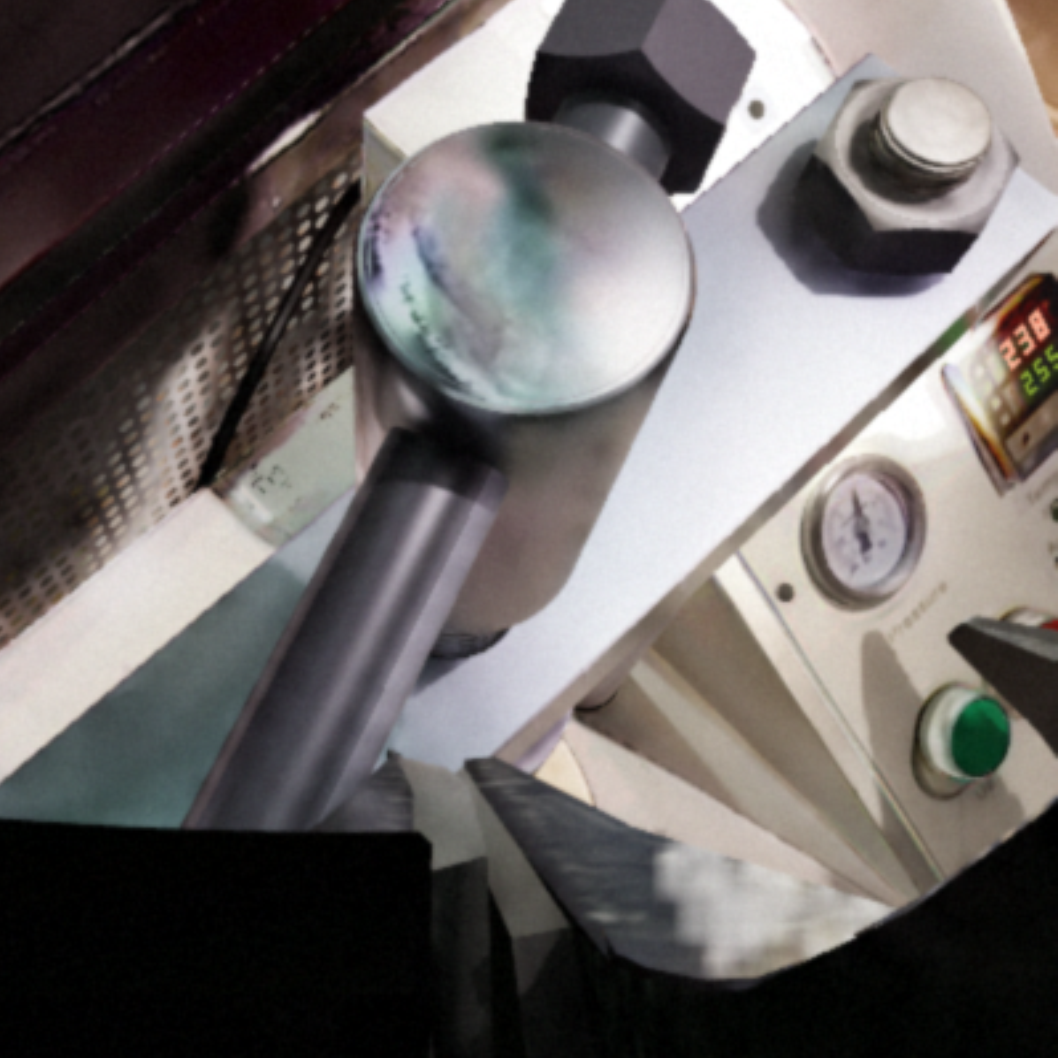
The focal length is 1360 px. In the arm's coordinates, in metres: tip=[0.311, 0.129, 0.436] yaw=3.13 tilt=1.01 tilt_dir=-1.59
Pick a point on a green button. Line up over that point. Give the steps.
Green button: at (985, 749)
Spot straight below the gripper: (376, 959)
Gap right in the image ≈ 0.186 m
Gap up in the image ≈ 0.060 m
Image right, in the arm's axes = (cos(yaw), sin(yaw)) = (cos(3.13), sin(3.13)) = (-1.000, 0.012)
Image up, in the arm's axes = (-sin(yaw), cos(yaw)) = (-0.012, -1.000)
Move = gap right * image right + gap up * image up = 0.186 * (-1.000, 0.012) + 0.060 * (-0.012, -1.000) = (-0.187, -0.058) m
New position = tip + move = (0.311, 0.129) + (-0.187, -0.058) = (0.124, 0.071) m
Distance to move = sqrt((-0.187)^2 + (-0.058)^2) = 0.196 m
Lined up already (within 0.02 m)? 0.196 >= 0.02, so no
